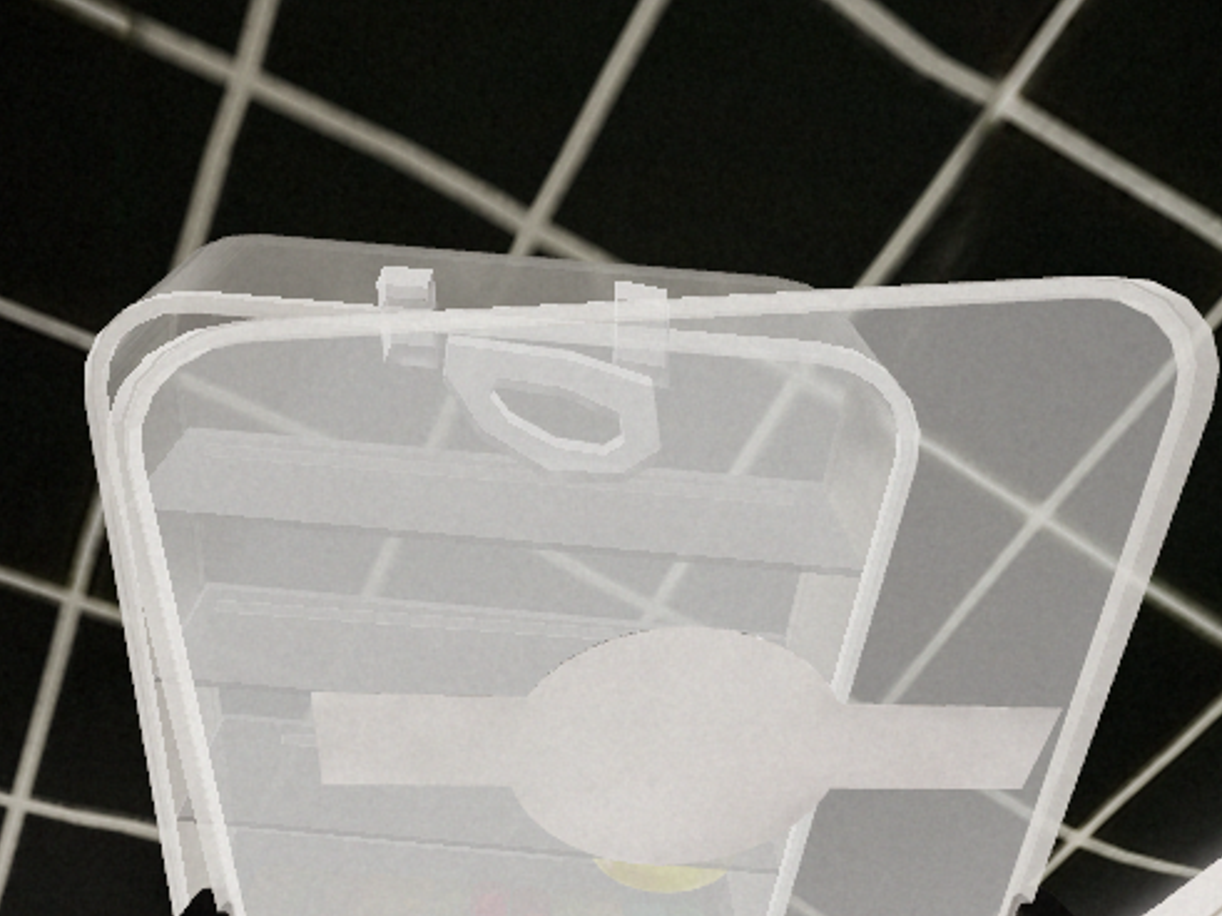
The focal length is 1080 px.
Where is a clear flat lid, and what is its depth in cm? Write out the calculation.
Location: (700, 576)
Edge pixels: (174, 732), (1112, 683)
Span in the image = √((1112 - 174)² + (732 - 683)²) = 939 px
Physical span ≈ 8.4 cm
Depth = focal length × physical span / span in the image = 1080 × 8.4 / 939 = 9.7 cm
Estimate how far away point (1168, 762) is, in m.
0.137
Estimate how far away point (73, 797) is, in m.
0.151
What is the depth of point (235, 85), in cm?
10.5
